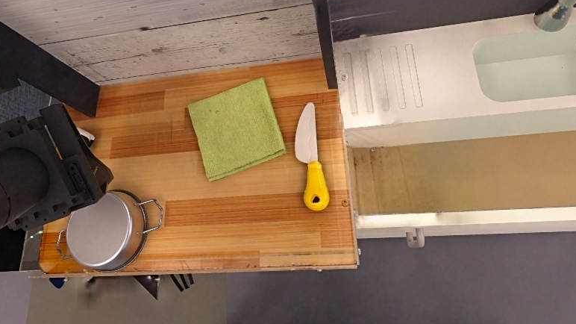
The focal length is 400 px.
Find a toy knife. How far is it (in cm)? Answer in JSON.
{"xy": [308, 131], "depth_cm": 47.4}
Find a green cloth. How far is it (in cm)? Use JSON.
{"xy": [241, 127], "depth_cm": 49.7}
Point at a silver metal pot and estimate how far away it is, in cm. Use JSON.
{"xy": [91, 234], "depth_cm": 46.8}
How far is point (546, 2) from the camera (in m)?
0.423
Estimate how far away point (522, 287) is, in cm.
81.0
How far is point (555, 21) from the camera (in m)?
0.416
